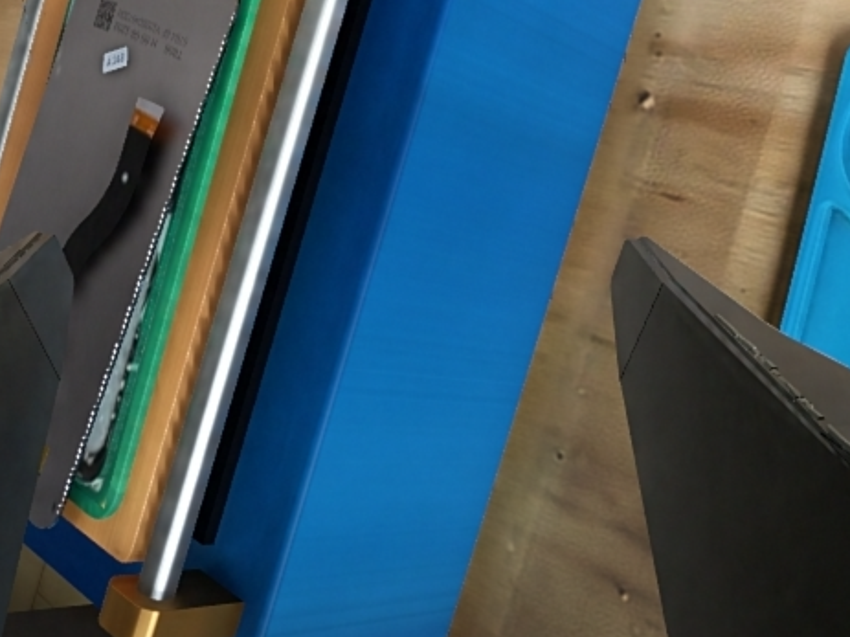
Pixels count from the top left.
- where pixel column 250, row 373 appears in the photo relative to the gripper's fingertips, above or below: below
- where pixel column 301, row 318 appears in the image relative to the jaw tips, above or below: below
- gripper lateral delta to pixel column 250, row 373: left by 1.3 inches
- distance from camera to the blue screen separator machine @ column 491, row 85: 12.0 inches
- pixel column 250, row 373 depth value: 12.1 inches
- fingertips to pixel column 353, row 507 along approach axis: 1.2 inches
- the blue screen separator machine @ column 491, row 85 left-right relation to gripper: right
